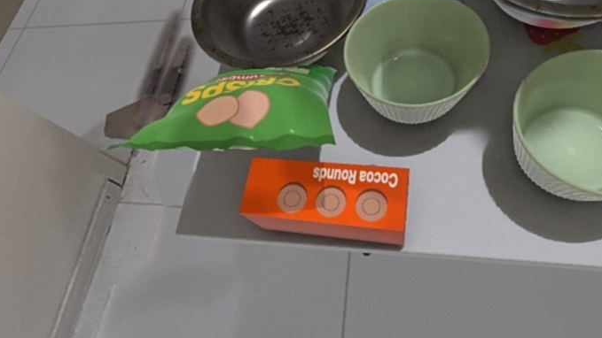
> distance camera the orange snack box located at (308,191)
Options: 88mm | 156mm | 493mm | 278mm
278mm
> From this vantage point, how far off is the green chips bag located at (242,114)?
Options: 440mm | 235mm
235mm
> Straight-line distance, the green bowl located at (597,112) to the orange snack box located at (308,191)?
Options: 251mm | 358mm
251mm
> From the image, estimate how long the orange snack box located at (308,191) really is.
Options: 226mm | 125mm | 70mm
125mm
